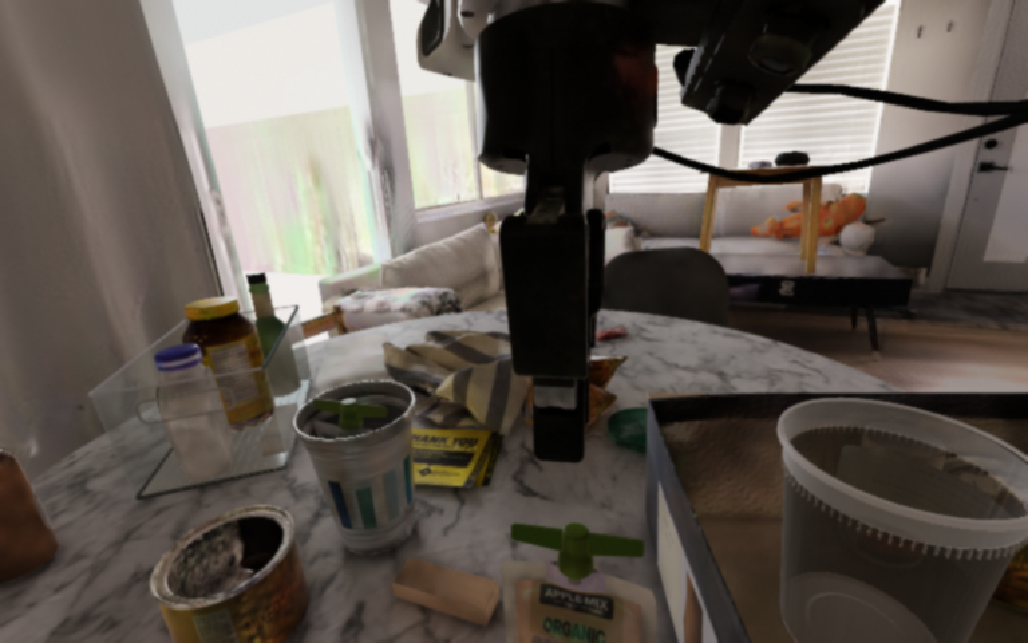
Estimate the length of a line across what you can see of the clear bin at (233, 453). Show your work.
Actual span: about 25.6 cm
Edges: (102, 423), (311, 378)
Span in the image = sqrt((311 - 102)^2 + (423 - 378)^2) = 214 px
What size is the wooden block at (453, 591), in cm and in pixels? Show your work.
Actual span: about 7.8 cm
Edges: (397, 573), (496, 605)
Span in the image = sqrt((496 - 397)^2 + (605 - 573)^2) = 104 px
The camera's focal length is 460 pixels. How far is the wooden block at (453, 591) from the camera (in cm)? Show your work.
Depth = focal length * actual span / span in the image = 460 * 7.8 / 104 = 34.5 cm
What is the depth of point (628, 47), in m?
0.16
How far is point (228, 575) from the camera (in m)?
0.34
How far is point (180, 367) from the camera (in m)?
0.46
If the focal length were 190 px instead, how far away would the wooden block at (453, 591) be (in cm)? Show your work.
Depth = focal length * actual span / span in the image = 190 * 7.8 / 104 = 14.2 cm
